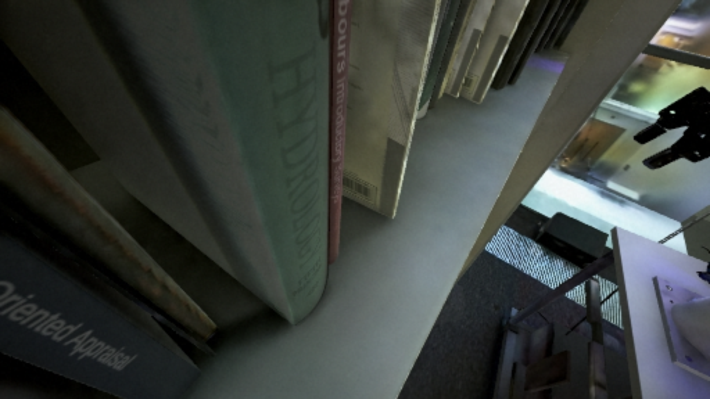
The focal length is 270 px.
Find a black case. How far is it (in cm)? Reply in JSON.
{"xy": [573, 247], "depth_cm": 167.5}
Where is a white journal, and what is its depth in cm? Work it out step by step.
Location: (487, 68)
Edge pixels: (479, 41), (504, 53)
Span in the image = √((504 − 479)² + (53 − 41)²) = 28 px
Physical span ≈ 3.8 cm
Depth = focal length × physical span ÷ span in the image = 270 × 3.8 ÷ 28 = 36.6 cm
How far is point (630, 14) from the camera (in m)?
0.609
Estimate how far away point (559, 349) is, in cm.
109.9
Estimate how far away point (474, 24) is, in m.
0.366
